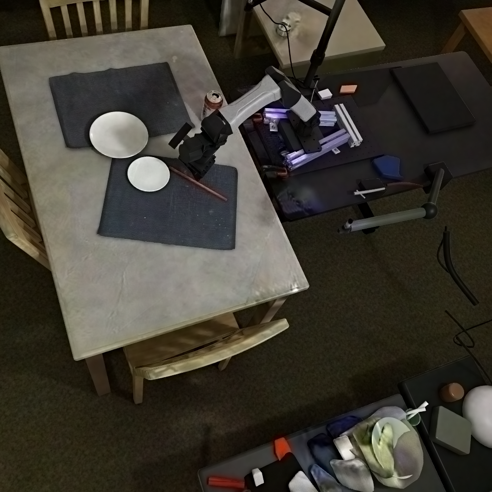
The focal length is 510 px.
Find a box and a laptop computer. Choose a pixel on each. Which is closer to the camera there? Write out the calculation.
Box: at (447, 431), depth ≈ 179.4 cm
Laptop computer: at (432, 97), depth ≈ 216.0 cm
Comparison: 179.4 < 216.0
Closer to the camera: box
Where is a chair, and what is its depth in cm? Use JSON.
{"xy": [147, 353], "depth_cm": 176.2}
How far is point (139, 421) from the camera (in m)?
2.082
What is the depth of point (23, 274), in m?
2.258
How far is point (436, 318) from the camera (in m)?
2.558
